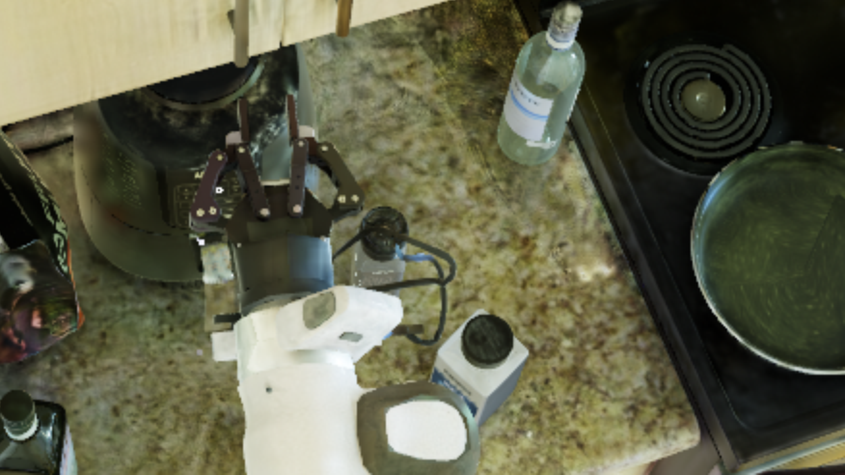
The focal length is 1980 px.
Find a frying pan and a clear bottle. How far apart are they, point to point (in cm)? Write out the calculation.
Frying pan: pixel (834, 300), depth ≈ 221.2 cm
Clear bottle: pixel (539, 78), depth ≈ 215.9 cm
Difference in the image plane ≈ 41.7 cm
Depth difference = 221.2 - 215.9 = 5.3 cm
Total distance = √(difference in the image plane² + depth difference²) = √(41.7² + 5.3²) = 42.0 cm
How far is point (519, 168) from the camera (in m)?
2.333
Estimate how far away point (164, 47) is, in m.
1.649
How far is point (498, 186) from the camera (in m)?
2.320
